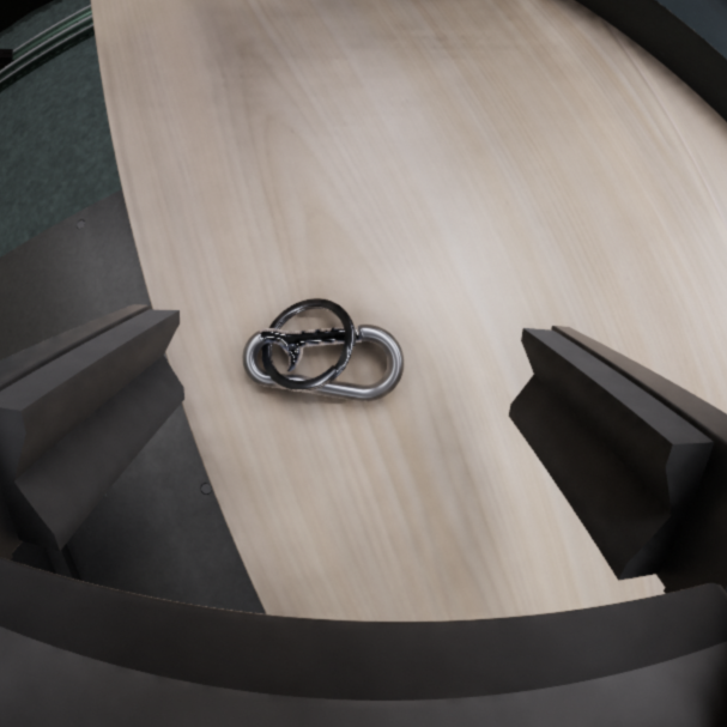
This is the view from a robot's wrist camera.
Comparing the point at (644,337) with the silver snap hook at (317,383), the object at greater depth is the point at (644,337).
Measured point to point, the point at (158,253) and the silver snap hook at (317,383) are 75 mm apart.
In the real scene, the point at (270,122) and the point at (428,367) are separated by 106 mm, point to point.
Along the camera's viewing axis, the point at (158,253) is 147 mm out.
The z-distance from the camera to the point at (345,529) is 140 mm.
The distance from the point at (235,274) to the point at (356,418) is 61 mm.
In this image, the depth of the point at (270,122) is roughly 153 mm.
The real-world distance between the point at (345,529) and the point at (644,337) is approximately 127 mm.
